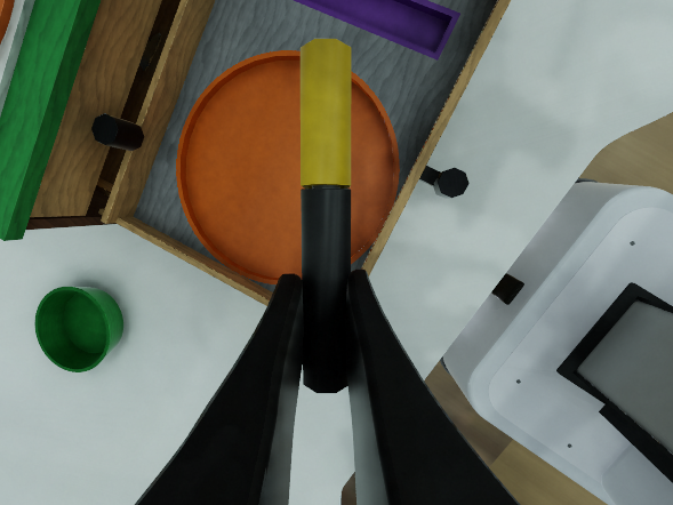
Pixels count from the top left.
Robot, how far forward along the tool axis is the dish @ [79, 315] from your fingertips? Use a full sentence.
Counting only the direction the gripper points, the dish @ [79, 315] is ahead of the jaw tips by 10.1 cm.

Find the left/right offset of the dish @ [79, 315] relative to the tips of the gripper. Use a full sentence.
Compared with the fingertips, the dish @ [79, 315] sits off to the side by 21.8 cm left.

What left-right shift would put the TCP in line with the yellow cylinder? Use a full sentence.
For the fingers to line up with the yellow cylinder, the hand should shift 0.1 cm left.

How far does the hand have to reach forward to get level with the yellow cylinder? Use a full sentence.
Ignoring sideways offset, the yellow cylinder is ahead of the fingertips along the tool axis by 1.7 cm.

